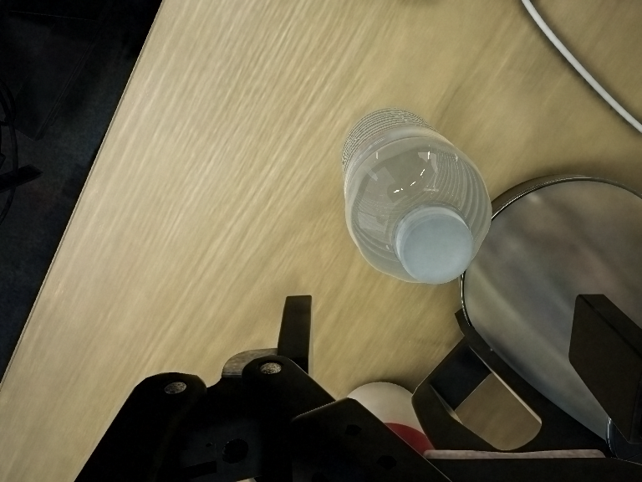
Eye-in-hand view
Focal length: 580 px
1. Should you shift left or right to be lined up with the surface at x=101, y=326?
Left
2. Relative to my gripper, is the white cable @ x=570, y=58 on the left or the right?
Right
3. Is the surface at x=369, y=267 less than 30 centimetres from where the fingers end? (Y/N)
Y
4. How far should you strafe to line up with the surface at x=360, y=320? Round it. Spell it out.
Left one centimetre
5. if the hand moves 11 centimetres straight ahead, does it still fall short of the surface at x=101, y=326
(Y/N)
Y
